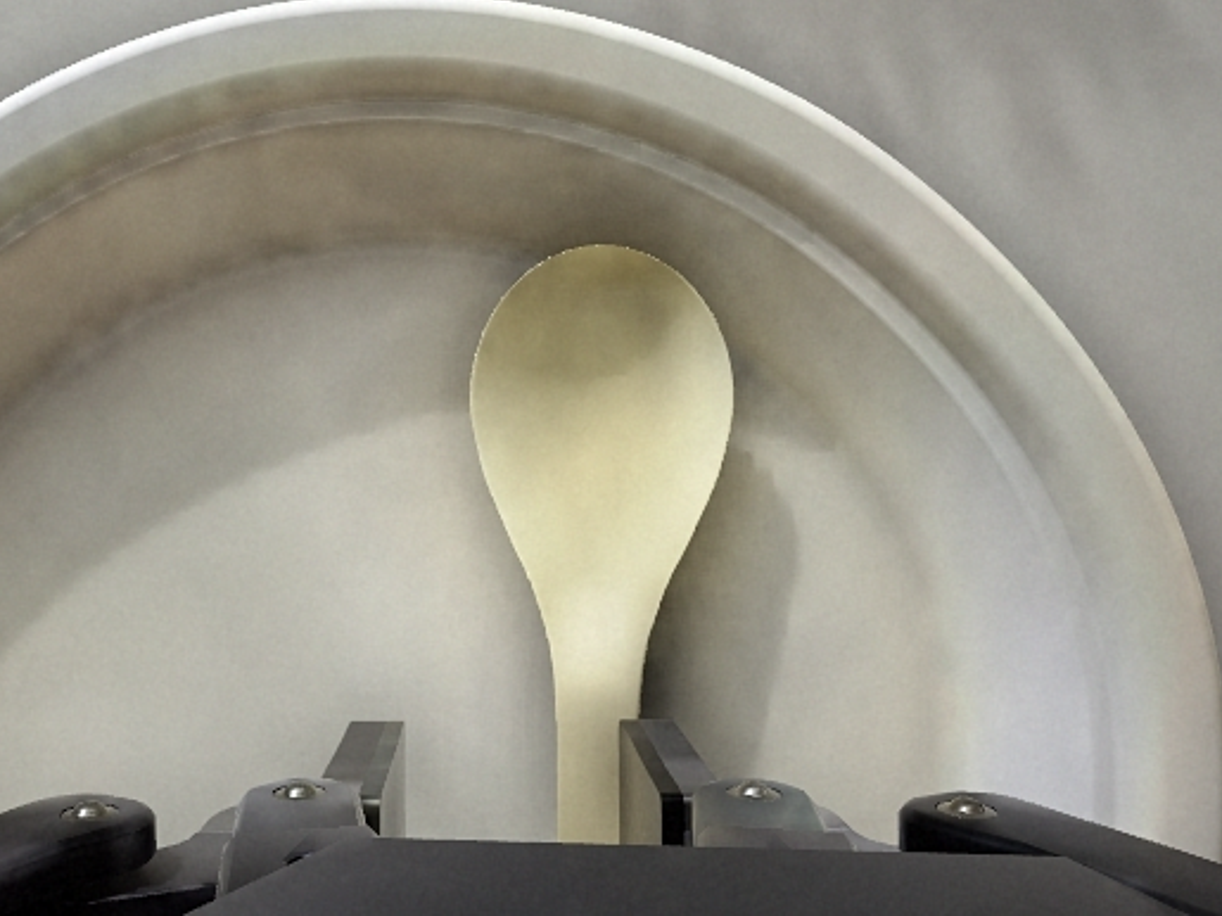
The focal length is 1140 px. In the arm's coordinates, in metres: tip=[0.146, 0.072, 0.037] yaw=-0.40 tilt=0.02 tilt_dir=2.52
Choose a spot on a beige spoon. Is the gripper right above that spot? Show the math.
Beige spoon: at (637, 364)
Where the gripper would land: (512, 762)
Gap right in the picture ≈ 0.018 m
Gap up in the picture ≈ 0.060 m
Picture right, in the arm's axes = (cos(yaw), sin(yaw)) = (cos(-0.40), sin(-0.40)) = (0.921, -0.389)
Picture up, in the arm's axes = (-sin(yaw), cos(yaw)) = (0.389, 0.921)
Move = gap right × picture right + gap up × picture up = 0.018 × (0.921, -0.389) + 0.060 × (0.389, 0.921) = (0.040, 0.048) m
New position = tip + move = (0.146, 0.072) + (0.040, 0.048) = (0.186, 0.120) m
Distance to move = √(0.040² + 0.048²) = 0.062 m
Lined up (within 0.02 m)? 0.062 ≥ 0.02, so no
